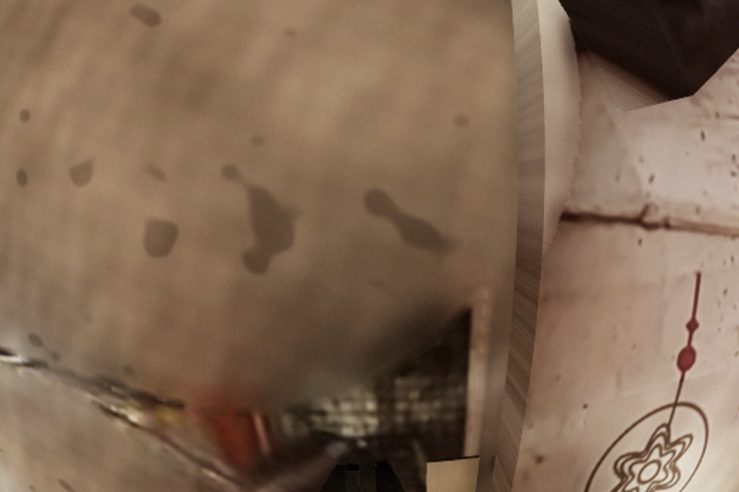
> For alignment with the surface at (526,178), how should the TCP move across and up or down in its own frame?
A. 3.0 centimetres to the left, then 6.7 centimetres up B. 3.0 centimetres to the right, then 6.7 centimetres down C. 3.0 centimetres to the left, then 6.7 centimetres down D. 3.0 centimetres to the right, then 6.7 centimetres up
D. 3.0 centimetres to the right, then 6.7 centimetres up
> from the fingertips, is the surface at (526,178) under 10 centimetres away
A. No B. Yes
B. Yes
